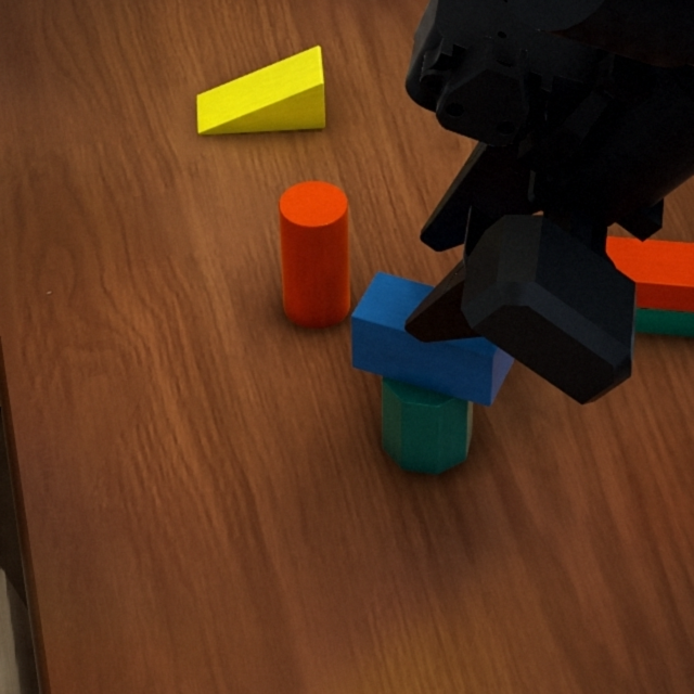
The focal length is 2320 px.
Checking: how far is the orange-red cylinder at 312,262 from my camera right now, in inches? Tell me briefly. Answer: Depth: 38.3 in.
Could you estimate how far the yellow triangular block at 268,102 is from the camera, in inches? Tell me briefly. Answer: 42.7 in from the camera.
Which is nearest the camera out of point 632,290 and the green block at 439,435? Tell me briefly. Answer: Point 632,290, I think.
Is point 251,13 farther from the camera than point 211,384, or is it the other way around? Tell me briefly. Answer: The farther one is point 251,13.
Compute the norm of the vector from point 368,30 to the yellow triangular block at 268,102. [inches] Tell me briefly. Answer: approx 3.6 in
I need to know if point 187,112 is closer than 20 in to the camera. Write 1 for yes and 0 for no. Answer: 0
